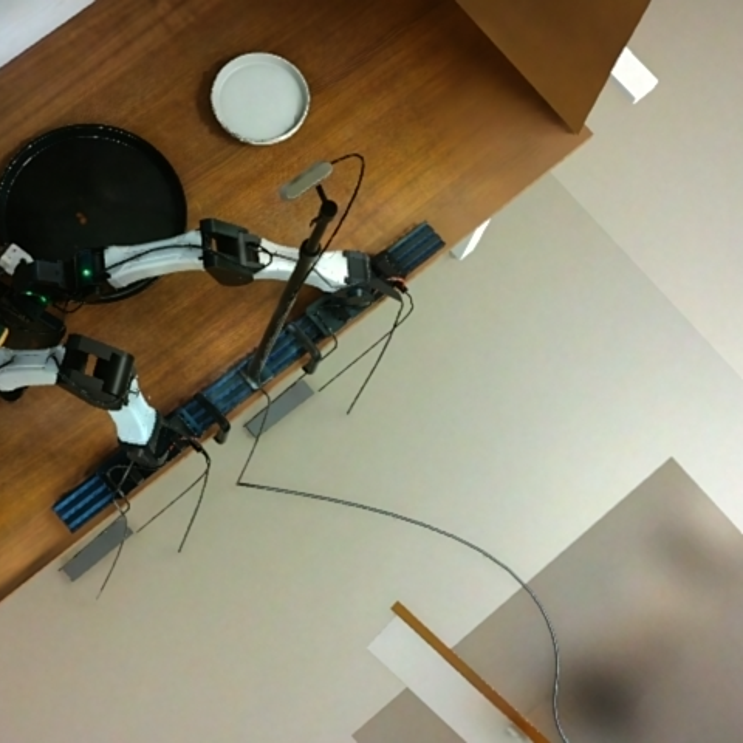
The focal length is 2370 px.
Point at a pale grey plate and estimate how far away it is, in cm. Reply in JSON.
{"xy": [240, 102], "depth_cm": 452.1}
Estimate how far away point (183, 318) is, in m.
4.397
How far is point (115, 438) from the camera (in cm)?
431.4
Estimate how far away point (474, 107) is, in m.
4.586
